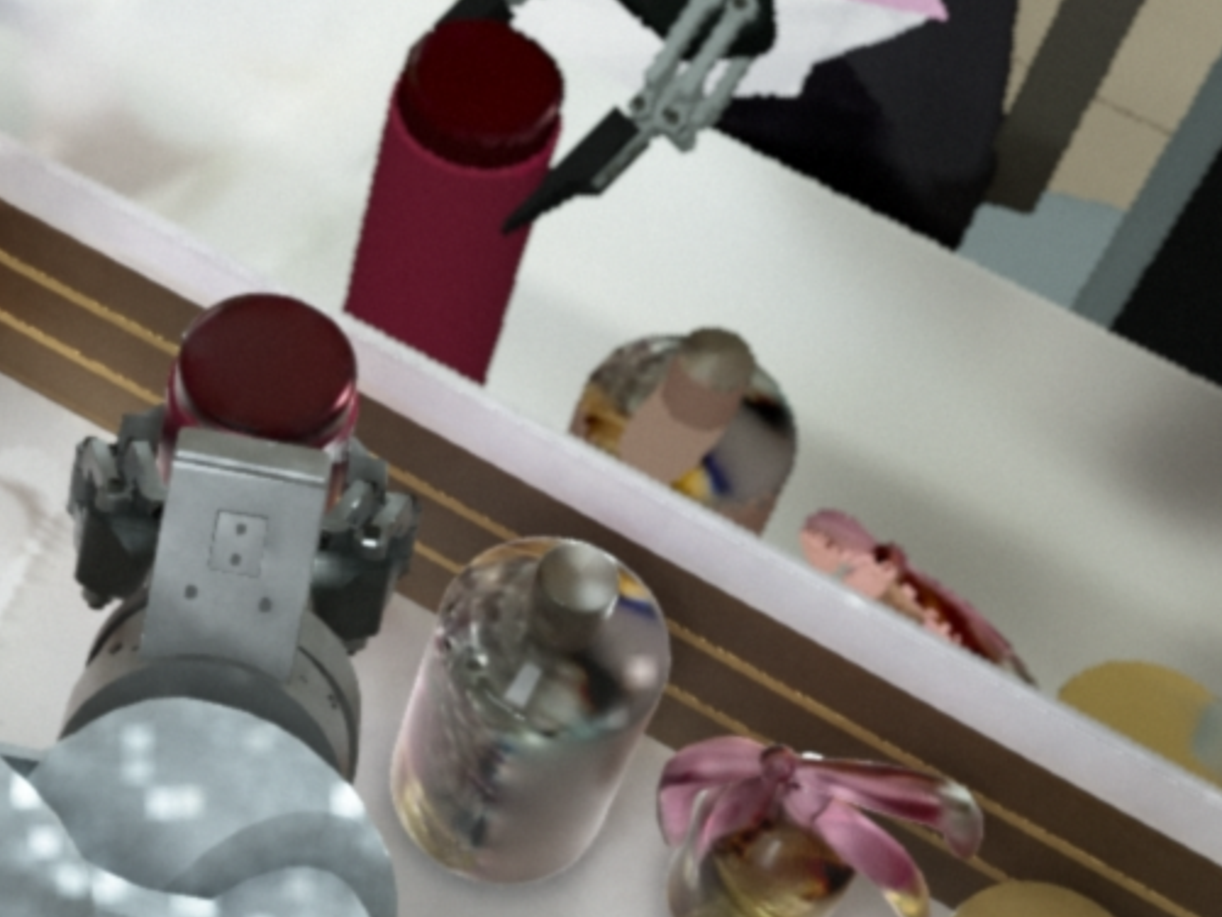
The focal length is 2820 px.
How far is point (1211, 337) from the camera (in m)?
0.79
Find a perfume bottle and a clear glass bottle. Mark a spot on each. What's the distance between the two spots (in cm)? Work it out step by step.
Perfume bottle: at (801, 823), depth ≈ 96.0 cm
Clear glass bottle: at (491, 784), depth ≈ 96.9 cm
Offset in the image plane ≈ 10.5 cm
Depth offset = 96.9 − 96.0 = 0.9 cm
Total distance = √(offset in the image plane² + depth offset²) = √(10.5² + 0.9²) = 10.5 cm
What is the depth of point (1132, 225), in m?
0.77
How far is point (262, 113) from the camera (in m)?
0.94
